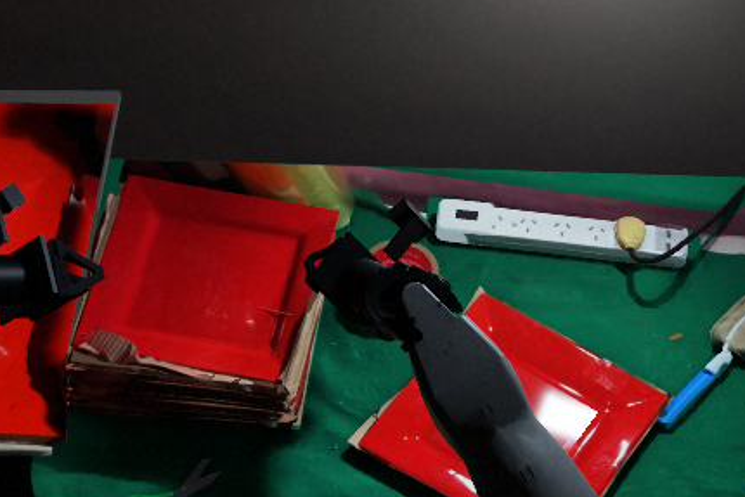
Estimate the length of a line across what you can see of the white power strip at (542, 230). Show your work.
Real size ~ 21.6 cm
Edge pixels: (436, 218), (616, 239)
Size in the image = sqrt((616 - 436)**2 + (239 - 218)**2) = 181 px
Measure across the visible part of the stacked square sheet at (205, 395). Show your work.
Real size ~ 23.8 cm
Edge pixels: (69, 380), (285, 404)
Size in the image = sqrt((285 - 69)**2 + (404 - 380)**2) = 217 px
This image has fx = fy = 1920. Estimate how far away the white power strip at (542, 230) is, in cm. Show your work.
Depth = focal length * real size / size in the image = 1920 * 21.6 / 181 = 229.1 cm
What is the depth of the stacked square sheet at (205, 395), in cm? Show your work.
Depth = focal length * real size / size in the image = 1920 * 23.8 / 217 = 210.6 cm
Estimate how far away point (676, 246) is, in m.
2.259
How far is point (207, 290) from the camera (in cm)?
215.1
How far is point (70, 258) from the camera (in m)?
2.084
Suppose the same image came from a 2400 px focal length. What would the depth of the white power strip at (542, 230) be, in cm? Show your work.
Depth = focal length * real size / size in the image = 2400 * 21.6 / 181 = 286.4 cm
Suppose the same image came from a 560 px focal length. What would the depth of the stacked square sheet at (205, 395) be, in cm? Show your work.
Depth = focal length * real size / size in the image = 560 * 23.8 / 217 = 61.4 cm
